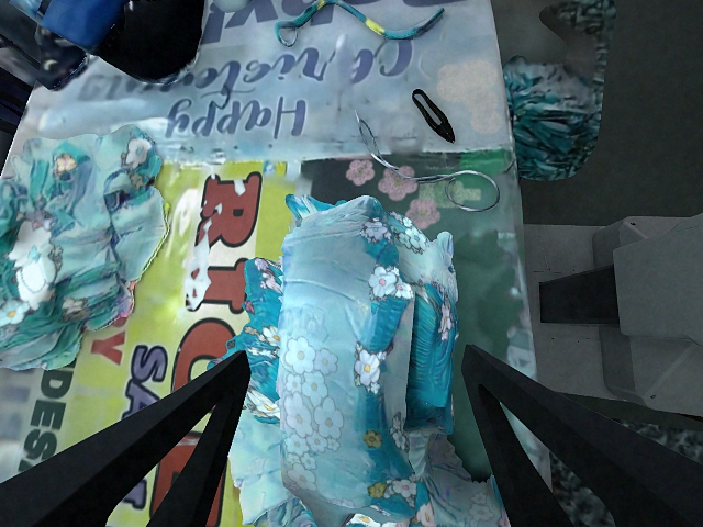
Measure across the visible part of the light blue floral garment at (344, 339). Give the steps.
Physical span ≈ 24.8 cm
Edge pixels: (344, 203), (346, 523)
Apparent span = sqrt((346 - 344)^2 + (523 - 203)^2) = 320 px
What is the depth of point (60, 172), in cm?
37.3
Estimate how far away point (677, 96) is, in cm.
109.1
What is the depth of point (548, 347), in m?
0.77
